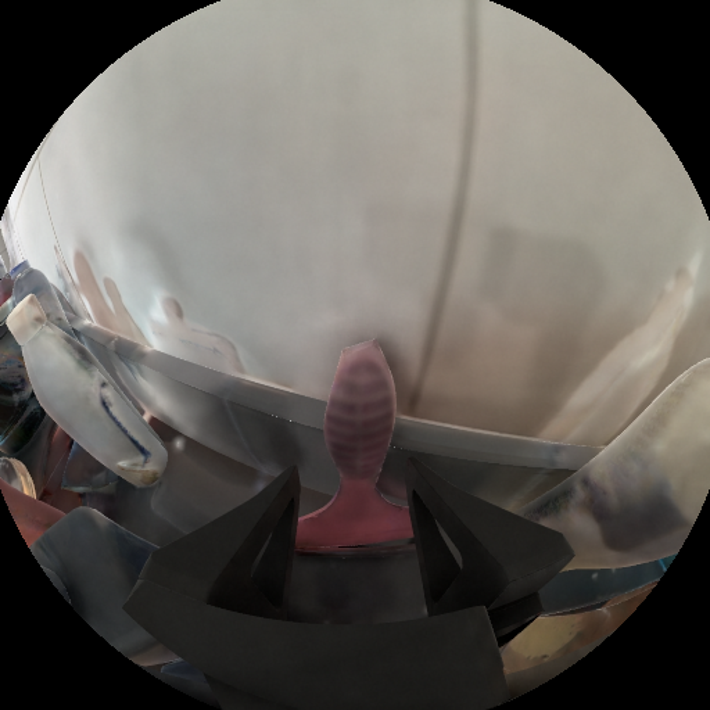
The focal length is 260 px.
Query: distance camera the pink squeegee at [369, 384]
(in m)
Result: 0.102 m.
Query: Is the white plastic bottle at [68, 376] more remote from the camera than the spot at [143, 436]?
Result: no
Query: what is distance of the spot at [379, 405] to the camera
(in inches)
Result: The depth is 4.2 in.
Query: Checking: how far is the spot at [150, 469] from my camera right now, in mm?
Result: 182 mm from the camera.
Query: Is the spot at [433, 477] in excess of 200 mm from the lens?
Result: no
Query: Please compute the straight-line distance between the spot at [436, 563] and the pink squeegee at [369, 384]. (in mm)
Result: approx 75 mm
